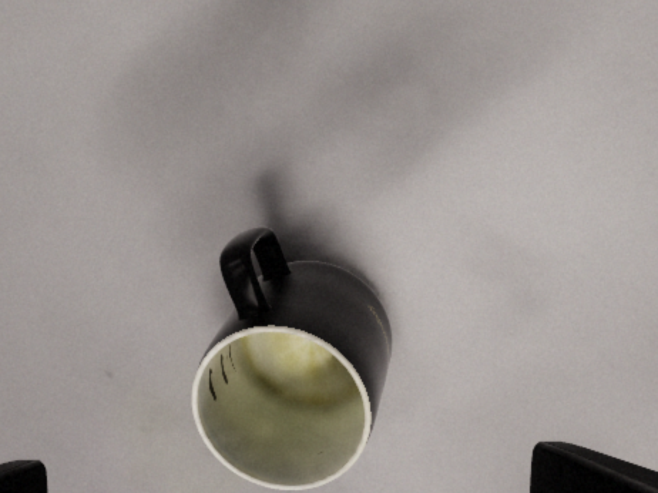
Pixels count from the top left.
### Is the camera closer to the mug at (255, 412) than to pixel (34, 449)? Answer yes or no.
yes

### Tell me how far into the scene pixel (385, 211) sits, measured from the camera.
30.5 centimetres

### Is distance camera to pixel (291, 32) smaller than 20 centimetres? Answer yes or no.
no

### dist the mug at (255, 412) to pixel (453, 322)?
12.3 centimetres

